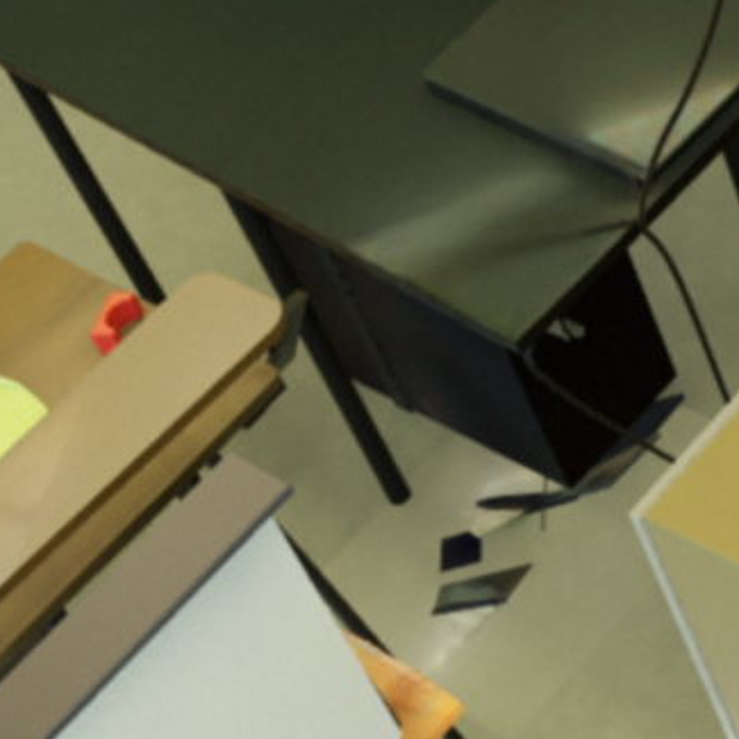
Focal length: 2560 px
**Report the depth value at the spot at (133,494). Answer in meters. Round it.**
2.5 m

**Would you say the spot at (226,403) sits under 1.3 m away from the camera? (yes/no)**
no

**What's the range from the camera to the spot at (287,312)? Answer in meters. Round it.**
2.4 m

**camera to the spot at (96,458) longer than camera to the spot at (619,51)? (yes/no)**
no

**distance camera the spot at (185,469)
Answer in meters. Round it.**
2.5 m

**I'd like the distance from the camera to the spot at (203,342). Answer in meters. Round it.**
2.4 m

